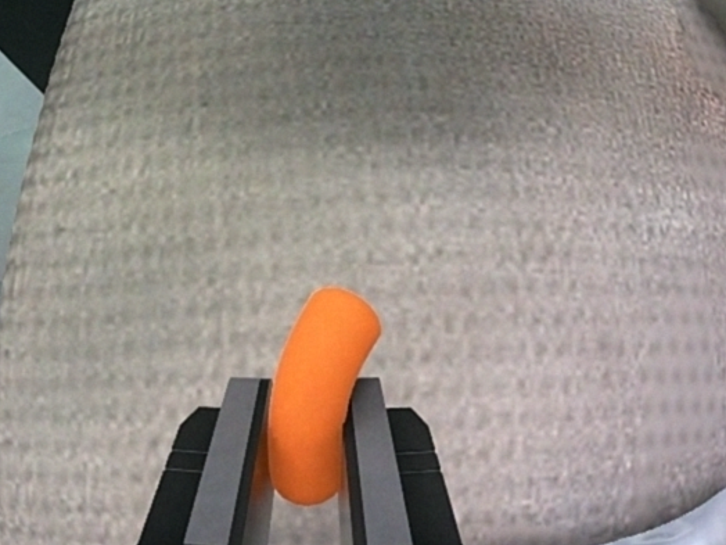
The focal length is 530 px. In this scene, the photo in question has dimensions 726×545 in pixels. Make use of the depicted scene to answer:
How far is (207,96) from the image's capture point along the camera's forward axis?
7.59 inches

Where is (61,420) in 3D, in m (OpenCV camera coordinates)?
(-0.108, 0.055, 0.166)

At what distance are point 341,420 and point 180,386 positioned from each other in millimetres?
115

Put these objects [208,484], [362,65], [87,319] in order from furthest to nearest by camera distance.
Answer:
[362,65], [87,319], [208,484]

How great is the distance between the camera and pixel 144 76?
0.195 m

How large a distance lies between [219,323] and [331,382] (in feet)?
0.374

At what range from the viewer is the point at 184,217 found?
0.599 feet

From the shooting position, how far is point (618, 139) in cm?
19.2

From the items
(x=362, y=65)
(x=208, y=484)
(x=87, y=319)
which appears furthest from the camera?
(x=362, y=65)

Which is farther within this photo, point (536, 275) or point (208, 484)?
point (536, 275)

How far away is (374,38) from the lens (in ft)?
0.653

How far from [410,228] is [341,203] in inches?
1.01

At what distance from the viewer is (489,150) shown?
190 mm

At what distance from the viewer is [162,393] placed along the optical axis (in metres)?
0.170

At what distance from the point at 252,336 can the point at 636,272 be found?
14.1 centimetres

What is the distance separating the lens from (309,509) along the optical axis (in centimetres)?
16.3

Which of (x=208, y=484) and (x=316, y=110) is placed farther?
(x=316, y=110)

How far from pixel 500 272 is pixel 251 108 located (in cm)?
11.0

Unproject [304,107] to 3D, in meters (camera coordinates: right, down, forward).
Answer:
(-0.022, -0.062, 0.192)

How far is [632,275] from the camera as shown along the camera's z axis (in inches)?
7.12

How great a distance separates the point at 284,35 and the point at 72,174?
0.102 metres

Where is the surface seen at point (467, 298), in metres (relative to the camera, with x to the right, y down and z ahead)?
(0.036, 0.009, 0.178)

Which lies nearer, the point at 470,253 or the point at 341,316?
the point at 341,316
